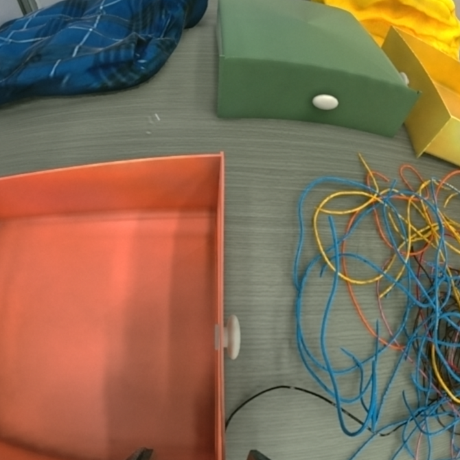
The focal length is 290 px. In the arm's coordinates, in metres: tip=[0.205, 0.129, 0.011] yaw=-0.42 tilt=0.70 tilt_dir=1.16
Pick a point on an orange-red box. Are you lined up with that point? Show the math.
Orange-red box: at (93, 375)
Spot straight below the gripper: (203, 415)
Error right in the image ≈ -0.072 m
Error up in the image ≈ 0.022 m
Image right, in the arm's axes = (cos(yaw), sin(yaw)) = (cos(-0.42), sin(-0.42)) = (0.913, -0.408)
Image up, in the arm's axes = (-sin(yaw), cos(yaw)) = (0.408, 0.913)
Move = error right × image right + error up × image up = -0.072 × (0.913, -0.408) + 0.022 × (0.408, 0.913) = (-0.057, 0.049) m
Target = tip + move = (0.205, 0.129) + (-0.057, 0.049) = (0.148, 0.178) m
Length of the move = √((-0.057)² + 0.049²) = 0.075 m
Lined up (within 0.02 m)? 0.075 ≥ 0.02, so no
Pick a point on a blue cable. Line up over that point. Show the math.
Blue cable: at (299, 296)
Spot straight below the gripper: (203, 415)
Error right in the image ≈ 0.064 m
Error up in the image ≈ 0.077 m
Image right, in the arm's axes = (cos(yaw), sin(yaw)) = (cos(-0.42), sin(-0.42)) = (0.913, -0.408)
Image up, in the arm's axes = (-sin(yaw), cos(yaw)) = (0.408, 0.913)
Move = error right × image right + error up × image up = 0.064 × (0.913, -0.408) + 0.077 × (0.408, 0.913) = (0.090, 0.044) m
Target = tip + move = (0.205, 0.129) + (0.090, 0.044) = (0.295, 0.173) m
Length of the move = √(0.090² + 0.044²) = 0.100 m
Already lined up (within 0.02 m)? 0.100 ≥ 0.02, so no
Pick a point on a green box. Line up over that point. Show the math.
Green box: at (262, 80)
Spot straight below the gripper: (203, 415)
Error right in the image ≈ 0.049 m
Error up in the image ≈ 0.244 m
Image right, in the arm's axes = (cos(yaw), sin(yaw)) = (cos(-0.42), sin(-0.42)) = (0.913, -0.408)
Image up, in the arm's axes = (-sin(yaw), cos(yaw)) = (0.408, 0.913)
Move = error right × image right + error up × image up = 0.049 × (0.913, -0.408) + 0.244 × (0.408, 0.913) = (0.144, 0.203) m
Target = tip + move = (0.205, 0.129) + (0.144, 0.203) = (0.349, 0.332) m
Length of the move = √(0.144² + 0.203²) = 0.249 m
Already lined up (within 0.02 m)? 0.249 ≥ 0.02, so no
